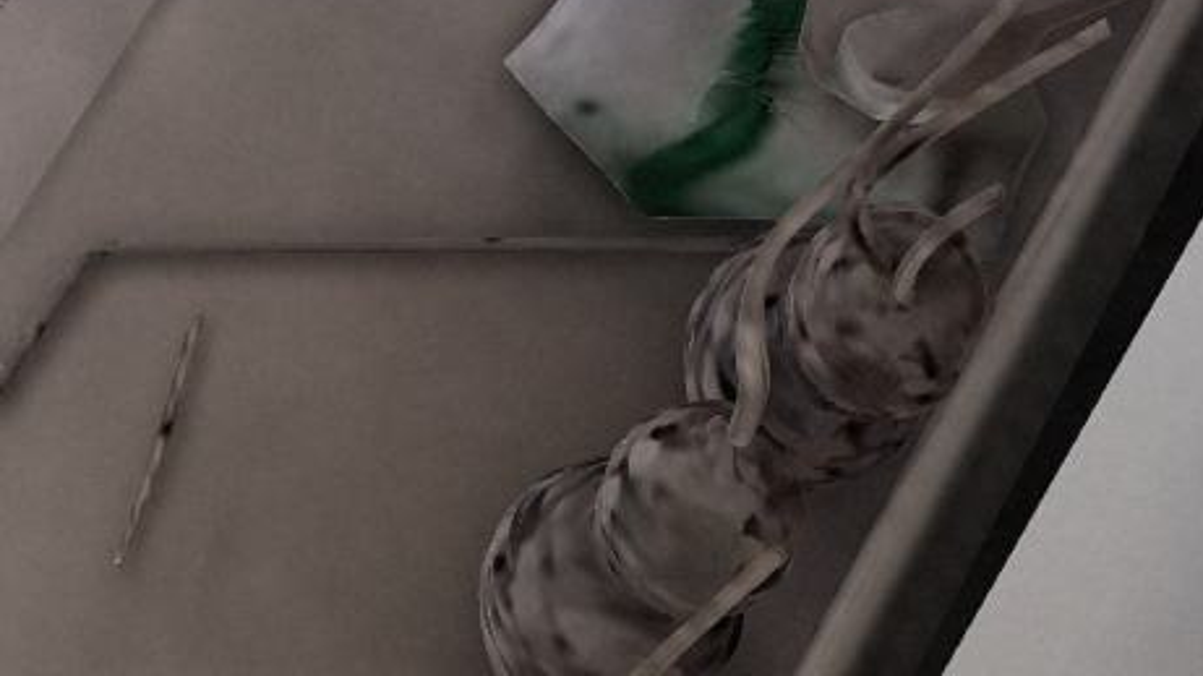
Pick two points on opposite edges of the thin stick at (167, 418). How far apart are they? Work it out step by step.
Physical span ≈ 7.3 cm
Edges: (121, 565), (200, 313)
Span in the image = √((200 - 121)² + (565 - 313)²) = 264 px
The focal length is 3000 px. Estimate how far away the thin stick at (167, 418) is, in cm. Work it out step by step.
Depth = focal length · physical span / span in the image = 3000 · 7.3 / 264 = 83.0 cm
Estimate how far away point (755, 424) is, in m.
0.725
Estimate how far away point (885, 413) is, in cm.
74.8
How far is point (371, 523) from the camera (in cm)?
81.7
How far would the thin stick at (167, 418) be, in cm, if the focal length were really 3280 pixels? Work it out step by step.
Depth = focal length · physical span / span in the image = 3280 · 7.3 / 264 = 90.7 cm
